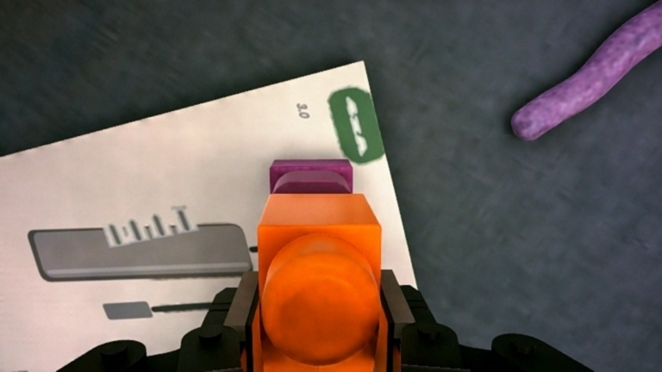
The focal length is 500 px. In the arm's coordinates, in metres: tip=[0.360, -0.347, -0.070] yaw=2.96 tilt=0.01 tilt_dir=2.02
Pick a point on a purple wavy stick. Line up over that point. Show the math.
Purple wavy stick: at (637, 31)
Going straight down, the gripper lands at: (317, 273)
Error right in the picture ~ 0.134 m
Error up in the picture ~ 0.086 m
Picture right, in the arm's axes = (cos(yaw), sin(yaw)) = (cos(2.96), sin(2.96)) = (-0.984, 0.181)
Picture up, in the arm's axes = (-sin(yaw), cos(yaw)) = (-0.181, -0.984)
Move = error right * picture right + error up * picture up = 0.134 * (-0.984, 0.181) + 0.086 * (-0.181, -0.984) = (-0.147, -0.060) m
Target = tip + move = (0.360, -0.347) + (-0.147, -0.060) = (0.213, -0.407) m
Length of the move = sqrt((-0.147)**2 + (-0.060)**2) = 0.159 m
Lined up already (within 0.02 m)? 0.159 >= 0.02, so no
